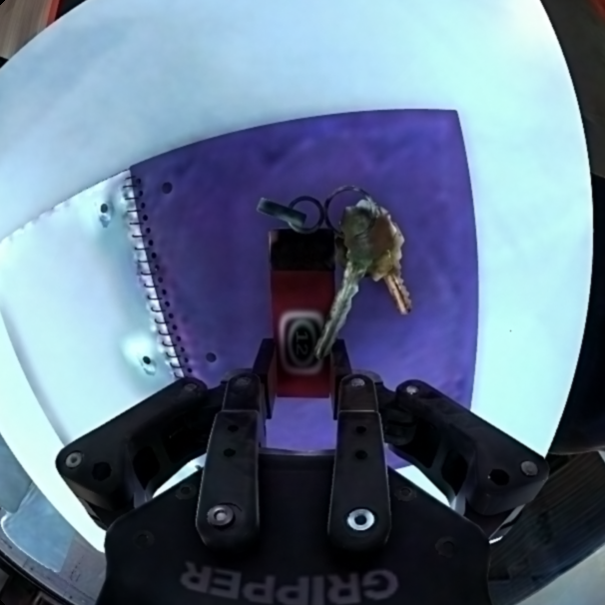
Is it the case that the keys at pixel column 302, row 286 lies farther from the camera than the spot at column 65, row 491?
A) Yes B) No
B
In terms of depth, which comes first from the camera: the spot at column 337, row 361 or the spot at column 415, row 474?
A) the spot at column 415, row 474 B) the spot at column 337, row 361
B
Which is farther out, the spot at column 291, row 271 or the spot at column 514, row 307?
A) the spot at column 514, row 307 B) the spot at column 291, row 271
A
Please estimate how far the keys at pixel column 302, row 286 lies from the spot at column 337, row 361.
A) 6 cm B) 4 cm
B
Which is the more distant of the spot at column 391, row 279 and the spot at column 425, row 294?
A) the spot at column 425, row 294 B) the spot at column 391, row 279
A
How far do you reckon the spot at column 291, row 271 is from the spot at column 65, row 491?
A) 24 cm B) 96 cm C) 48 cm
C
